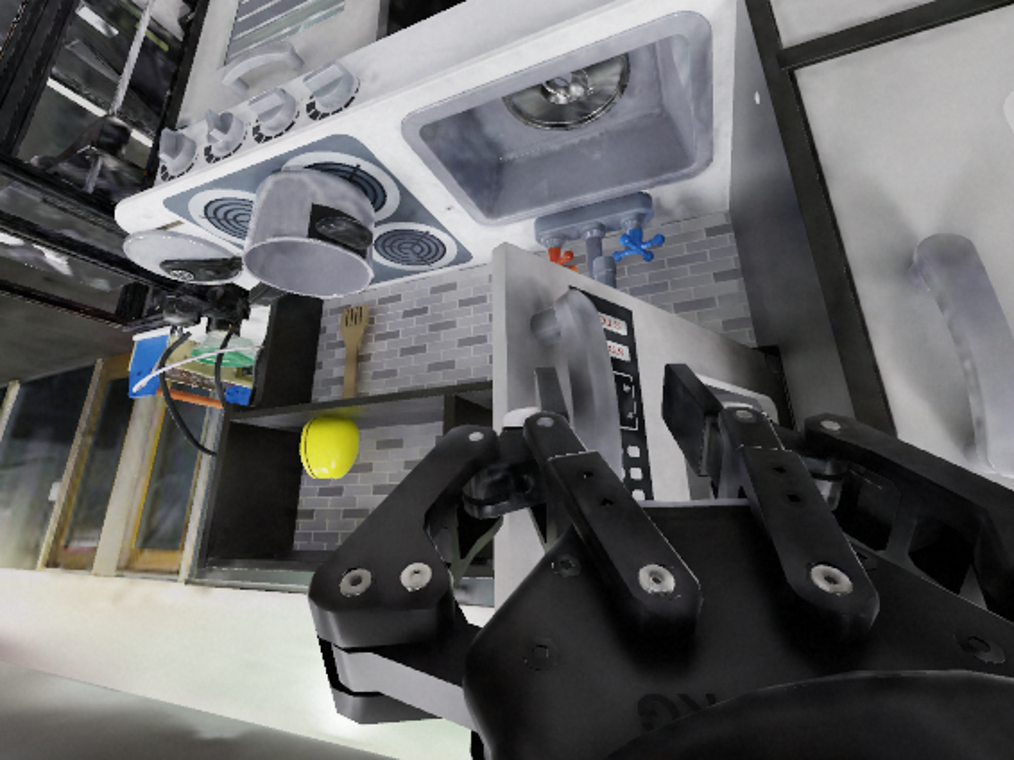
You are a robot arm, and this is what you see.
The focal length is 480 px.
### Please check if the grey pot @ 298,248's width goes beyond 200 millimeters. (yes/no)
no

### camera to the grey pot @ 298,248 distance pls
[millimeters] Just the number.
539

